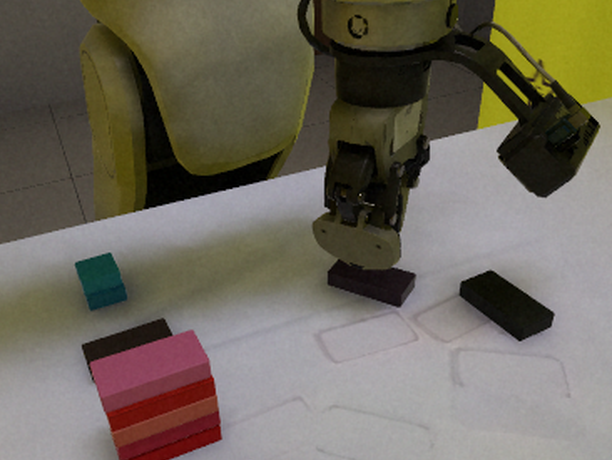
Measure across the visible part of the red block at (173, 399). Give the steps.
Actual size ≈ 5.9 cm
Opposite edges: (109, 423), (215, 385)
Apparent size = √((215 - 109)² + (423 - 385)²) = 113 px
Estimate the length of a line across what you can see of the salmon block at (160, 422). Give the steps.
Actual size ≈ 6.0 cm
Opposite edges: (114, 439), (218, 403)
Apparent size = √((218 - 114)² + (439 - 403)²) = 110 px
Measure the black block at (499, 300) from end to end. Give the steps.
Actual size ≈ 6.2 cm
Opposite edges: (468, 278), (542, 331)
Apparent size = √((542 - 468)² + (331 - 278)²) = 91 px
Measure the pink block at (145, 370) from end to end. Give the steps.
Actual size ≈ 5.9 cm
Opposite edges: (97, 387), (205, 351)
Apparent size = √((205 - 97)² + (387 - 351)²) = 114 px
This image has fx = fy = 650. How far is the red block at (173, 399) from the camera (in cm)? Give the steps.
Depth = focal length · actual size / apparent size = 650 · 5.9 / 113 = 33.9 cm
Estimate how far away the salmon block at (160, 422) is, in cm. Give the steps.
Depth = focal length · actual size / apparent size = 650 · 6.0 / 110 = 35.5 cm
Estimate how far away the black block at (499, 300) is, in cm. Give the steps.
Depth = focal length · actual size / apparent size = 650 · 6.2 / 91 = 44.3 cm
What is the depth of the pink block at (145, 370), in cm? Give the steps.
Depth = focal length · actual size / apparent size = 650 · 5.9 / 114 = 33.6 cm
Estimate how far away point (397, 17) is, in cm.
34.0
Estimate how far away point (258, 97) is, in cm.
64.0
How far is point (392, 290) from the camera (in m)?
0.46
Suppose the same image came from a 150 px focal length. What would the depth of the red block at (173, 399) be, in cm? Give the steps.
Depth = focal length · actual size / apparent size = 150 · 5.9 / 113 = 7.8 cm
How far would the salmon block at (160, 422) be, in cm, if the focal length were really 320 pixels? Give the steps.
Depth = focal length · actual size / apparent size = 320 · 6.0 / 110 = 17.5 cm
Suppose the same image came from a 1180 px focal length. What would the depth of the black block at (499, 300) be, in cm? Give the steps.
Depth = focal length · actual size / apparent size = 1180 · 6.2 / 91 = 80.4 cm
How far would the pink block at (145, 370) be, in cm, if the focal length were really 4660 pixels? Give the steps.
Depth = focal length · actual size / apparent size = 4660 · 5.9 / 114 = 241.2 cm
